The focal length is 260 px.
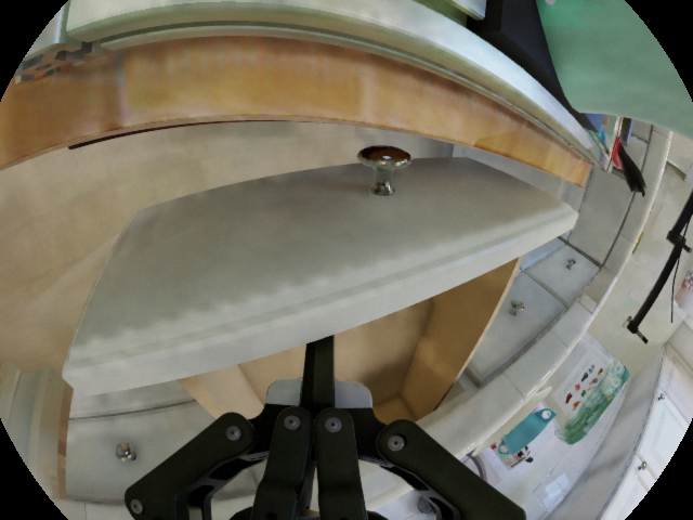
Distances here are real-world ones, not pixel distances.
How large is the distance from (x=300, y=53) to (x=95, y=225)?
1.056 meters

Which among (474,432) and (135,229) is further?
(474,432)

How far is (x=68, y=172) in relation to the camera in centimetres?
49.3

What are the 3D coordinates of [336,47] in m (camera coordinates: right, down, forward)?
(-0.004, -0.084, 0.080)

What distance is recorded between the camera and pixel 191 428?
259mm

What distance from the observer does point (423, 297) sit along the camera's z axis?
4.13 inches

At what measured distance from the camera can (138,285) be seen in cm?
8.3

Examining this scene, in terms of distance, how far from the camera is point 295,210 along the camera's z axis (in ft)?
0.432

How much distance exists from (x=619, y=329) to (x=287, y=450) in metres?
1.710

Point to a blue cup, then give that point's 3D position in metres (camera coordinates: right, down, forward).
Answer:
(521, 432), at (0.317, 0.314, 0.328)

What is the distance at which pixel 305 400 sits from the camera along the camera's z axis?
0.075 metres

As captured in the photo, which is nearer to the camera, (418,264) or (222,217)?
(418,264)

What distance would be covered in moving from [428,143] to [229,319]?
1211 millimetres

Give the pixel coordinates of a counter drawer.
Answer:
(565, 281)

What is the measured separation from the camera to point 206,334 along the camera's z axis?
71 mm

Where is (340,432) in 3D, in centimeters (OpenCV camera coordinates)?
(-0.2, 5.0, 6.4)

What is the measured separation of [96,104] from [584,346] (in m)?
0.904

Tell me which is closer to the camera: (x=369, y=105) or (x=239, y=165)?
(x=369, y=105)

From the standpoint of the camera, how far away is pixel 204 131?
0.687 meters
